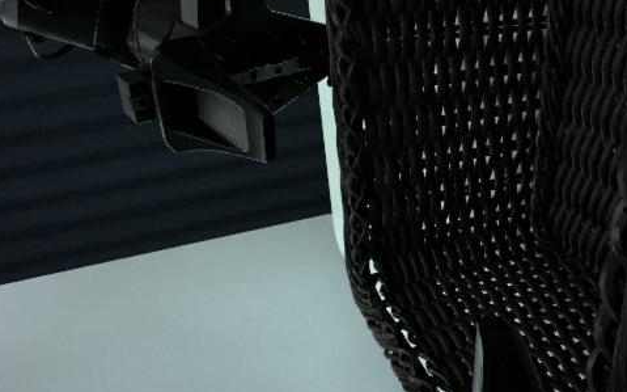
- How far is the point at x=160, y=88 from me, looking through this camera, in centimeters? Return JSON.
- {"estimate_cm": 27.1}
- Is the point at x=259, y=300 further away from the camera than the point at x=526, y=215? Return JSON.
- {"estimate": true}
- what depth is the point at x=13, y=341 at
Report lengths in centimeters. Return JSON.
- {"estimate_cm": 72.0}
